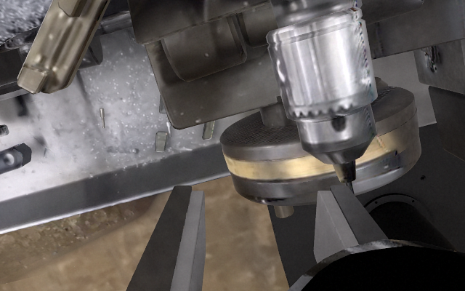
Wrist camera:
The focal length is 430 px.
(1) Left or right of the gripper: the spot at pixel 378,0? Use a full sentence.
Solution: To bring the tool in line with the spot at pixel 378,0, nudge it right.
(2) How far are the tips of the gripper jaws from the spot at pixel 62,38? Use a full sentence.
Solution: From the fingertips, the distance to the spot at pixel 62,38 comes to 16.5 cm.
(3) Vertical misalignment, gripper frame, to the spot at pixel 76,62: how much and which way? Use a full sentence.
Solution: The gripper's vertical error to the spot at pixel 76,62, expressed in its own frame, is 2.2 cm up.
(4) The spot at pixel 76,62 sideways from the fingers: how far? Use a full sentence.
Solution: The left/right gap between the gripper fingers and the spot at pixel 76,62 measures 8.8 cm to the left.
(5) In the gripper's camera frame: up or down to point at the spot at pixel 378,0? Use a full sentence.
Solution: In the camera picture, the vertical way to aim at the spot at pixel 378,0 is up.
